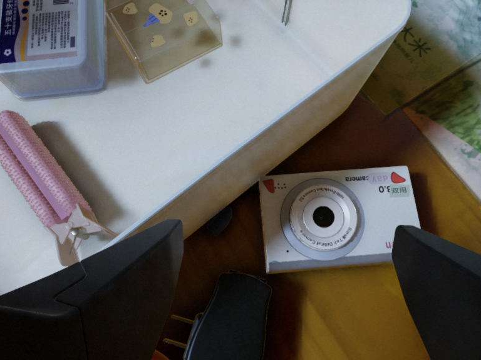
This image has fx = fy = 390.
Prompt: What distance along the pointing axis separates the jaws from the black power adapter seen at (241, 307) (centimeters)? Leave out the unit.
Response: 7.4

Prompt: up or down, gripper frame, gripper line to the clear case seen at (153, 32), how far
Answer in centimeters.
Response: 5.6 up

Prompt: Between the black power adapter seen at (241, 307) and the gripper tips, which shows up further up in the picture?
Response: The gripper tips

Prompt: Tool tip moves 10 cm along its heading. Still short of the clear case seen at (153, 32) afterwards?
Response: Yep

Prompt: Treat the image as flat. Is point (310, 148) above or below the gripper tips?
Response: Above

